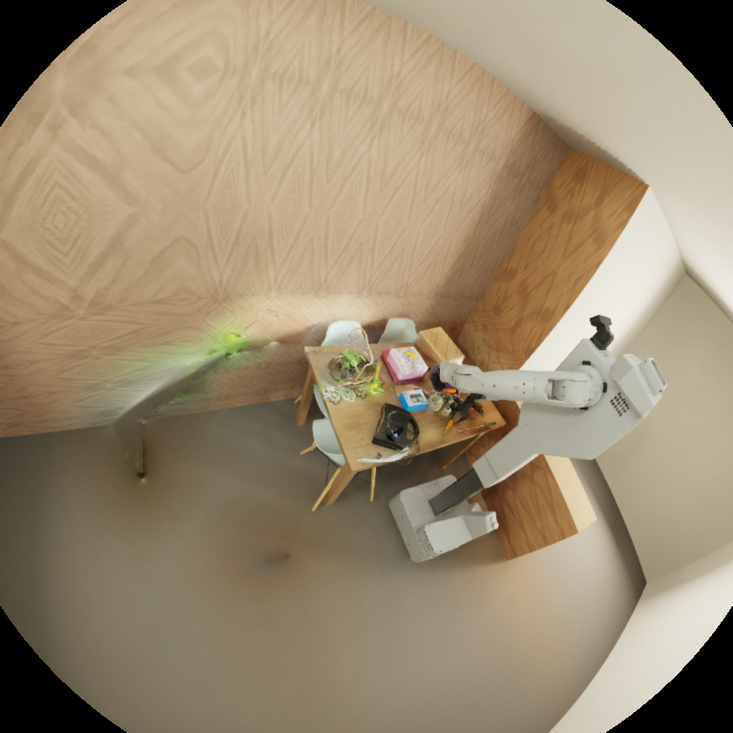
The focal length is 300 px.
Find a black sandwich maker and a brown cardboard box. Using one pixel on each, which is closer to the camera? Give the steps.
Black sandwich maker: pixel (390, 428), depth ≈ 144.7 cm
Brown cardboard box: pixel (435, 343), depth ≈ 199.4 cm
Comparison: 144.7 < 199.4
Closer to the camera: black sandwich maker
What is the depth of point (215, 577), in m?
1.295
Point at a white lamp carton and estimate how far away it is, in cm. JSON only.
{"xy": [409, 397], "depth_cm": 166.0}
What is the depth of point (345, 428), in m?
1.460
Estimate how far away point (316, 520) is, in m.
1.774
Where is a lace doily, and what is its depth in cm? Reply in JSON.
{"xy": [346, 395], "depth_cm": 160.3}
